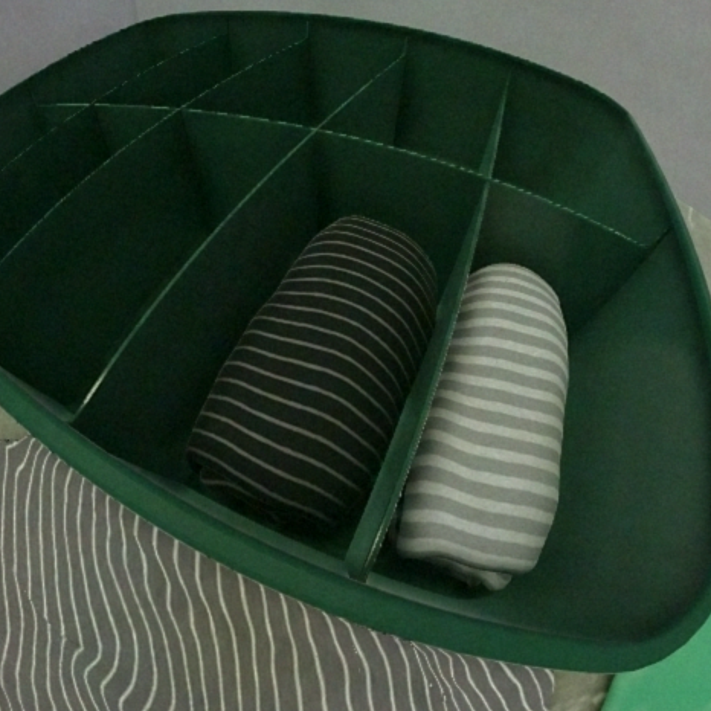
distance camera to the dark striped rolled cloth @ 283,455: 89 mm
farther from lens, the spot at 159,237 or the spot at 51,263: The spot at 159,237
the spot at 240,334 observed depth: 124 mm
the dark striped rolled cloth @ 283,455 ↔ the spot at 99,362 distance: 101 mm
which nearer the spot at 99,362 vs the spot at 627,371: The spot at 627,371
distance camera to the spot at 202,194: 163 mm
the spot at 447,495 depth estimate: 85 mm
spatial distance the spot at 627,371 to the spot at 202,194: 183 mm
